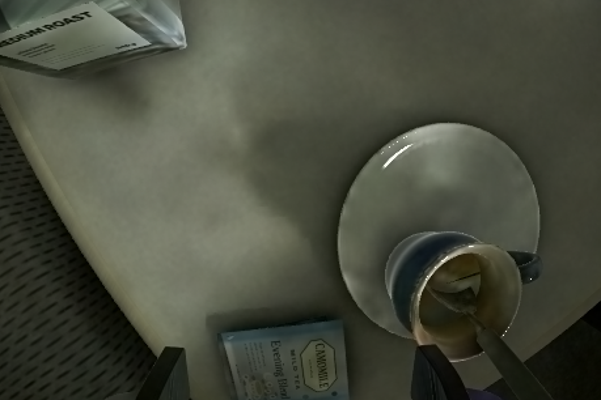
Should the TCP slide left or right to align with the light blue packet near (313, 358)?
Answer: Looks like right.
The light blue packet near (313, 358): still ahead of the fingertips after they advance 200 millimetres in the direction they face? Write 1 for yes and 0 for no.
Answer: 0
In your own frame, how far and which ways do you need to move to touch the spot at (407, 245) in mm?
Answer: Head 62 millimetres to the right, 20 millimetres up and 88 millimetres forward.
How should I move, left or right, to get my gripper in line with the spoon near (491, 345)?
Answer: Looks like right.
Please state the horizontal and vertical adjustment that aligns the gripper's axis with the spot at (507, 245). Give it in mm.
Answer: 141 millimetres to the right and 10 millimetres up, then it's aligned.
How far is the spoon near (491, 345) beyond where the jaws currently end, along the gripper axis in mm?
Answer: The spoon near (491, 345): 32 millimetres.
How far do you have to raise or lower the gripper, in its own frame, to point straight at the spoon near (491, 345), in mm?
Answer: The gripper's vertical error to the spoon near (491, 345), expressed in its own frame, is 18 millimetres down.
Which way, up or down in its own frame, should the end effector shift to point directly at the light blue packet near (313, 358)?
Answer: In the tool frame, the vertical direction toward the light blue packet near (313, 358) is down.
